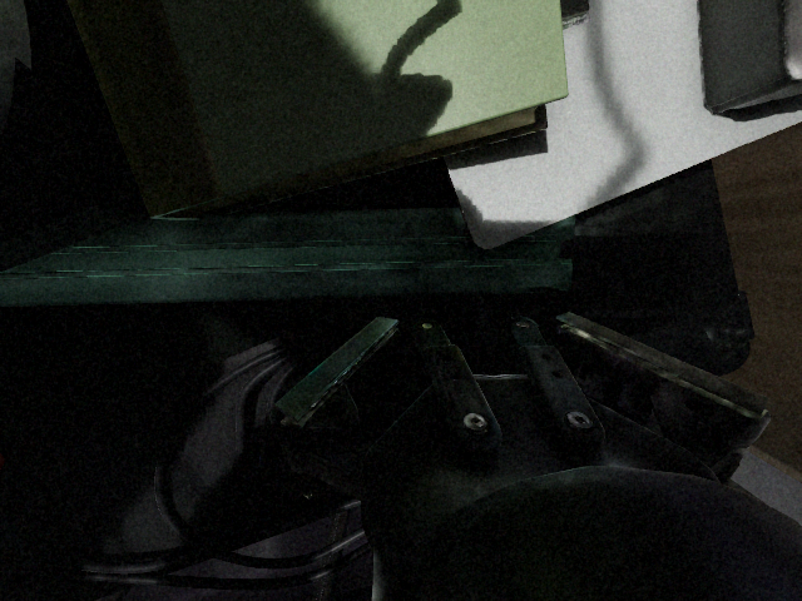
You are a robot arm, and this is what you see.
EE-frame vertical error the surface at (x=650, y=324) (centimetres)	down 1.9
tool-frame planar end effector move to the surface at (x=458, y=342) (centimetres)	right 0.6 and down 2.9
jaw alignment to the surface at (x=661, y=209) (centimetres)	right 12.4 and up 4.9
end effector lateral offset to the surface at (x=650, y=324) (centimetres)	right 12.8
